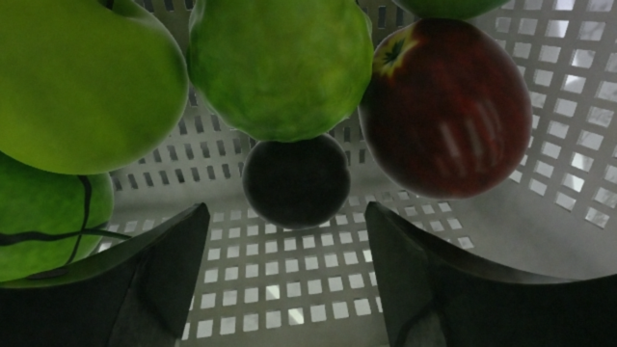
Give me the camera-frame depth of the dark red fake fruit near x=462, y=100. Around 0.118 metres.
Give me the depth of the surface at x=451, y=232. Around 0.179 metres.
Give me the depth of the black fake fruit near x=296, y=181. Around 0.150 metres.
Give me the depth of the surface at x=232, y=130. Around 0.188 metres.
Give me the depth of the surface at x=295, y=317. Around 0.283 metres.
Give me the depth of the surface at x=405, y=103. Around 0.125 metres.
